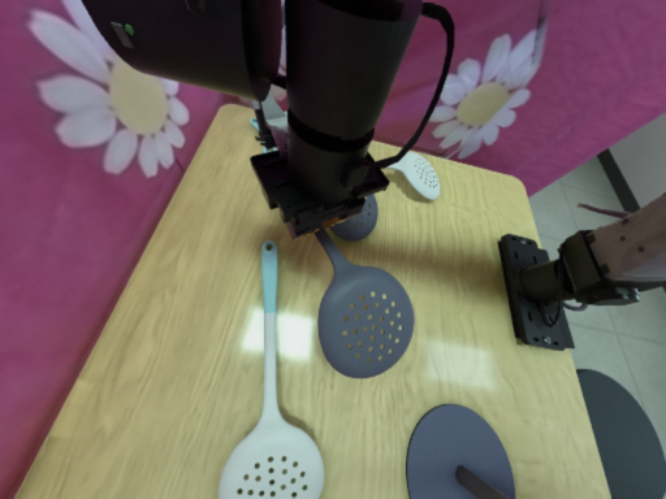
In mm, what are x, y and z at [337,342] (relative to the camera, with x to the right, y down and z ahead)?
(4, 89, 203)

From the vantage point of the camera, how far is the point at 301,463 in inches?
8.36

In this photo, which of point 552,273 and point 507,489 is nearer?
point 507,489

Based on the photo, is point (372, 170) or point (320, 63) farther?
point (372, 170)

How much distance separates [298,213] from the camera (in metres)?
0.16

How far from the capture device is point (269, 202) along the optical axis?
0.16 m

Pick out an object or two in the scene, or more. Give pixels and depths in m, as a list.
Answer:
- skimmer (359, 278): 0.212 m

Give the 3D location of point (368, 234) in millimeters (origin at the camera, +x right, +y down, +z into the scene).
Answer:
(63, -26, 375)

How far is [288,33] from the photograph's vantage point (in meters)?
0.09

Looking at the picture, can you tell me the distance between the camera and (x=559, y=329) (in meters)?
0.35

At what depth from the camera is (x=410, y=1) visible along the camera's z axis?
0.283 feet

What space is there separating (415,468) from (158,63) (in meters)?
0.42

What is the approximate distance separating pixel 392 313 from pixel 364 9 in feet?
0.71

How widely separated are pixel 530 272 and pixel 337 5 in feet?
1.47

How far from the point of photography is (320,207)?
0.16 m

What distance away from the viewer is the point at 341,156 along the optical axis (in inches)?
5.07

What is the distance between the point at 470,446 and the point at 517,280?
10.33 inches

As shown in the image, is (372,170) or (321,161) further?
(372,170)
